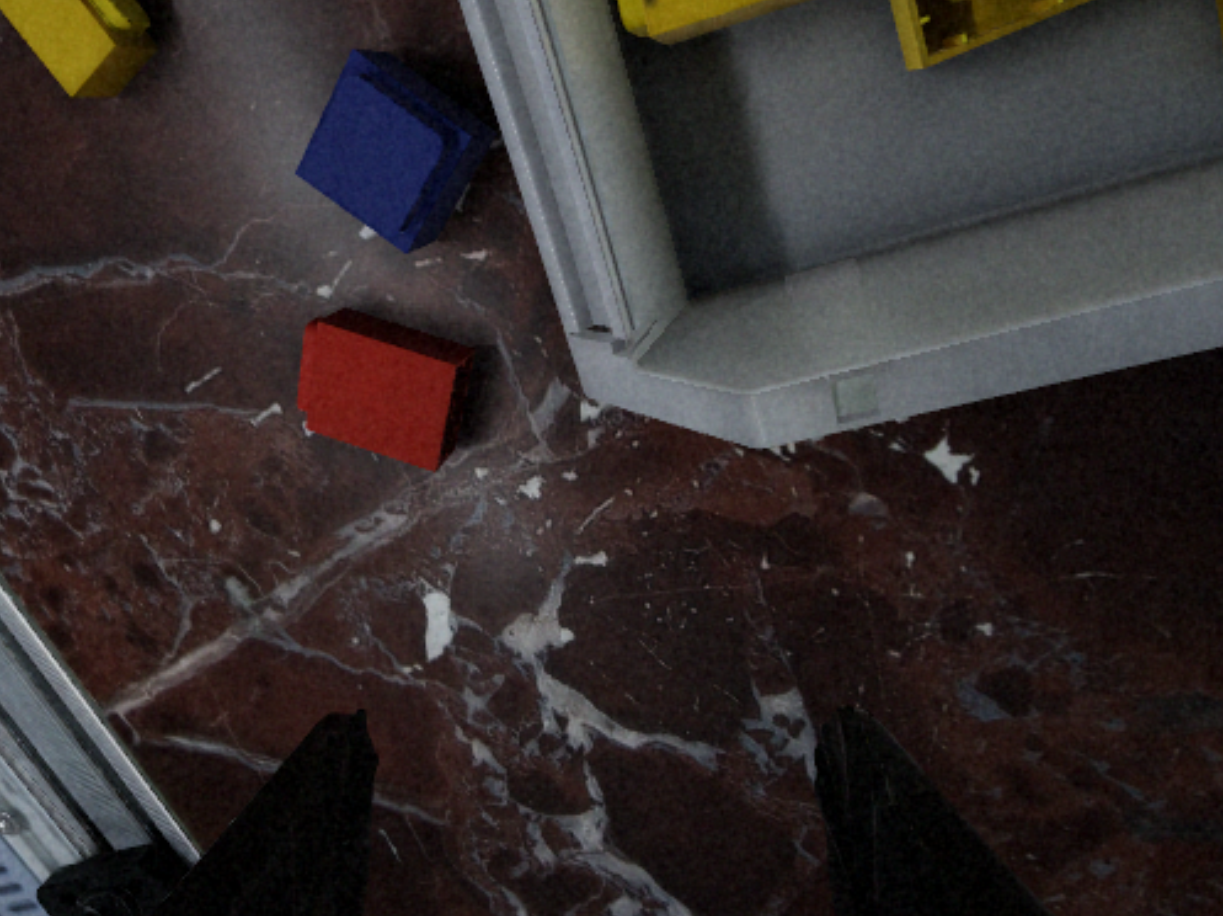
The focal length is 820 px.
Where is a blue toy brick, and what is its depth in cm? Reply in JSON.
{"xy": [360, 161], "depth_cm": 18.5}
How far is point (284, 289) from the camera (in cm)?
22.8
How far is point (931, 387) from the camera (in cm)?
12.5
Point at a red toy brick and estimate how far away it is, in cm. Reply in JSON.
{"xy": [407, 414], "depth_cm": 21.8}
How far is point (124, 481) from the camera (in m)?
0.267
